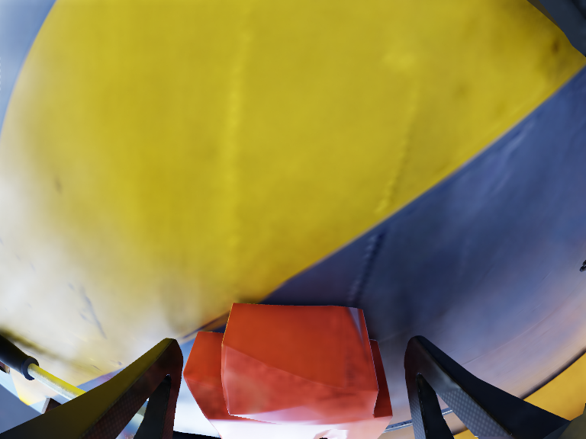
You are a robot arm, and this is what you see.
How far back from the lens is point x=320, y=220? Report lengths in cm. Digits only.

6.5

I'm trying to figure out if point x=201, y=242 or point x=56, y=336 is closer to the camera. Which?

point x=201, y=242

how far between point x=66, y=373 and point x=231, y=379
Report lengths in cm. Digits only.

22.5

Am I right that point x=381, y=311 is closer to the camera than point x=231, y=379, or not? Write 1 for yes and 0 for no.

0

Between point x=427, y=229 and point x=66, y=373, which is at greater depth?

point x=66, y=373

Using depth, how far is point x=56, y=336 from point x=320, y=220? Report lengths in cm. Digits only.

17.8

